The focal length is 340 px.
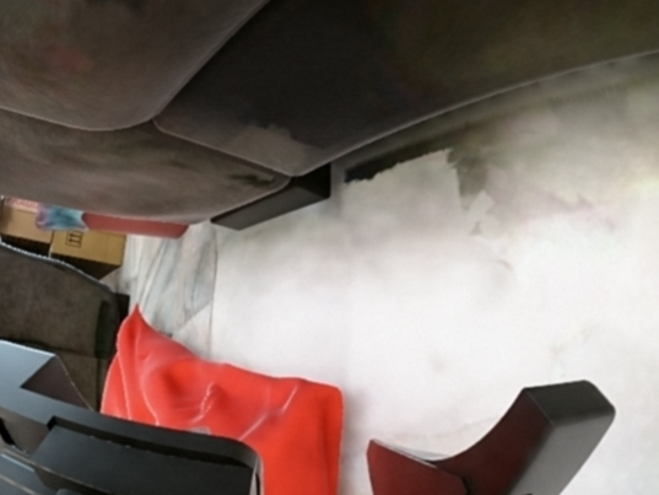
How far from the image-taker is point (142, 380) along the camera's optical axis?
0.41 m

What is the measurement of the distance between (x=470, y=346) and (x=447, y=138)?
0.18m

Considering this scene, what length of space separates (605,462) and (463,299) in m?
0.17

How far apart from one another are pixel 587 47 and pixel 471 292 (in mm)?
193

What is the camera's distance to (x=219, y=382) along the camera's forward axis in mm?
353

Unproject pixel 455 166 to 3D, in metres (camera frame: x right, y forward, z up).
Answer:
(0.112, 0.284, 0.071)

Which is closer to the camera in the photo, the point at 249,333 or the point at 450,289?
the point at 450,289

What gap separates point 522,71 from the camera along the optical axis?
0.17 meters

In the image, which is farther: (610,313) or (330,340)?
(330,340)

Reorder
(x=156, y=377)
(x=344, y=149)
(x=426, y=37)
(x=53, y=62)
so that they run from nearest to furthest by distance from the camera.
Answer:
(x=53, y=62), (x=426, y=37), (x=344, y=149), (x=156, y=377)

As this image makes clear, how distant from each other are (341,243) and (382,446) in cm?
25.0

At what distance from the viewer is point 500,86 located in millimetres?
191

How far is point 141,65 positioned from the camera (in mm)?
127

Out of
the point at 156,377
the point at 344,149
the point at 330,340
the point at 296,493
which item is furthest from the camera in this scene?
the point at 156,377

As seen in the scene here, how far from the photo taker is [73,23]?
8.6 cm

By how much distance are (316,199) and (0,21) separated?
332 millimetres

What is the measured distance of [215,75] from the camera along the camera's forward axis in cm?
17.4

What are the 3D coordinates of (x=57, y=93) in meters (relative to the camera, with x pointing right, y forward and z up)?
(-0.137, 0.125, 0.083)

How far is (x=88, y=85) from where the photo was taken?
12.5 cm

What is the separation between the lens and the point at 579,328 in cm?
18.9

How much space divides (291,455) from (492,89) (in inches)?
11.52

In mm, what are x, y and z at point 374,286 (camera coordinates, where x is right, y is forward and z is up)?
(42, 317, -36)
